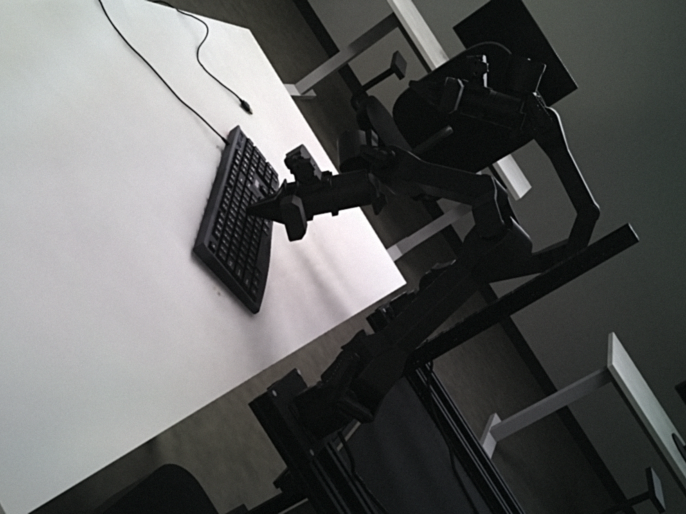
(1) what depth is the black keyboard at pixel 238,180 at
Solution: 5.1 ft
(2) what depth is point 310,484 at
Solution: 4.2 ft
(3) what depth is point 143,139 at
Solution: 4.6 ft
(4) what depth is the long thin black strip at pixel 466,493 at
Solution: 5.8 ft
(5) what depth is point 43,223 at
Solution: 3.5 ft
